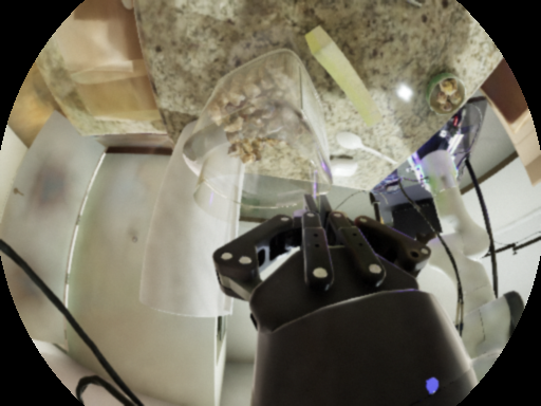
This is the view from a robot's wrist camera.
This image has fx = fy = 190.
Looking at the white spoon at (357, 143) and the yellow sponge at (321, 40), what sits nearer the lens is the yellow sponge.
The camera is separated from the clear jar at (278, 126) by 114 mm.
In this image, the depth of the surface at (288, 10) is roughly 123 mm.
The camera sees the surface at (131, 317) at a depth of 1074 mm.
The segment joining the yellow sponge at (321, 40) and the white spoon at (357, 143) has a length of 208 mm.
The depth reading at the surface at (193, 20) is 128 mm.
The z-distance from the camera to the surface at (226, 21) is 135 mm.
